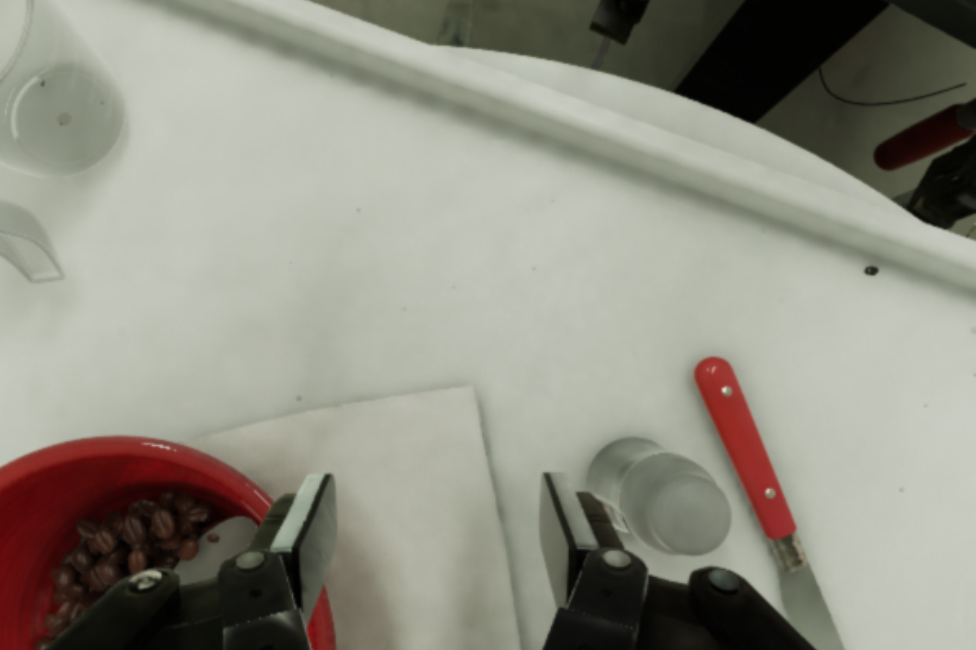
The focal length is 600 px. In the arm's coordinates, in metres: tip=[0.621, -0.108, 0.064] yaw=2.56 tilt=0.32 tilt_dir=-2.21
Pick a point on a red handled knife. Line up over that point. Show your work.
Red handled knife: at (795, 585)
Spot straight below the gripper: (440, 454)
Error right in the picture ≈ 0.162 m
Error up in the picture ≈ -0.060 m
Picture right, in the arm's axes = (cos(yaw), sin(yaw)) = (cos(2.56), sin(2.56)) = (-0.836, 0.549)
Picture up, in the arm's axes = (-sin(yaw), cos(yaw)) = (-0.549, -0.836)
Move = error right × picture right + error up × picture up = 0.162 × (-0.836, 0.549) + (-0.060) × (-0.549, -0.836) = (-0.102, 0.139) m
Goal = tip + move = (0.621, -0.108) + (-0.102, 0.139) = (0.519, 0.031) m
Distance to move = √((-0.102)² + 0.139²) = 0.172 m
Lined up before the move (within 0.02 m)? 0.172 ≥ 0.02, so no
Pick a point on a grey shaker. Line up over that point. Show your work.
Grey shaker: at (618, 476)
Spot straight below the gripper: (440, 454)
Error right in the picture ≈ 0.073 m
Error up in the picture ≈ -0.006 m
Picture right, in the arm's axes = (cos(yaw), sin(yaw)) = (cos(2.56), sin(2.56)) = (-0.836, 0.549)
Picture up, in the arm's axes = (-sin(yaw), cos(yaw)) = (-0.549, -0.836)
Move = error right × picture right + error up × picture up = 0.073 × (-0.836, 0.549) + (-0.006) × (-0.549, -0.836) = (-0.058, 0.045) m
Goal = tip + move = (0.621, -0.108) + (-0.058, 0.045) = (0.563, -0.063) m
Distance to move = √((-0.058)² + 0.045²) = 0.073 m
Lined up before the move (within 0.02 m)? 0.073 ≥ 0.02, so no
